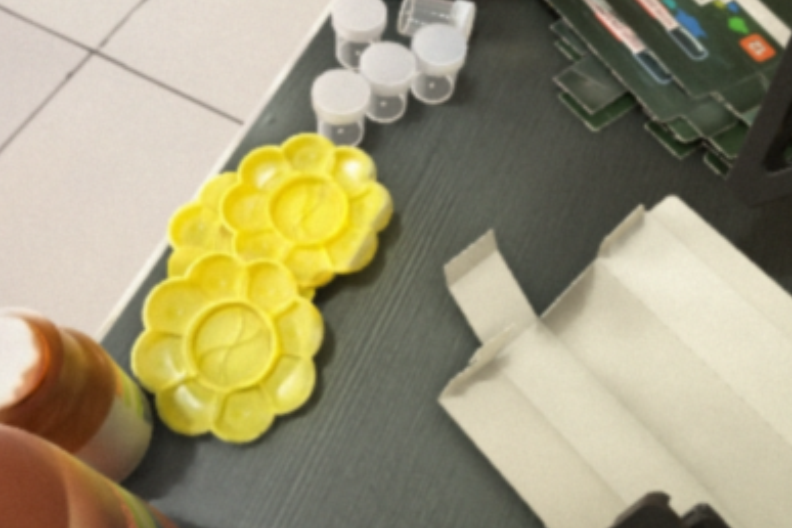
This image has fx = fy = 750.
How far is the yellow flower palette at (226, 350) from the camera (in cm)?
32.6
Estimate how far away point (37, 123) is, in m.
0.703
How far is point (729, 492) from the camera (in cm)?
32.3
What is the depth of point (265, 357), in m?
0.339
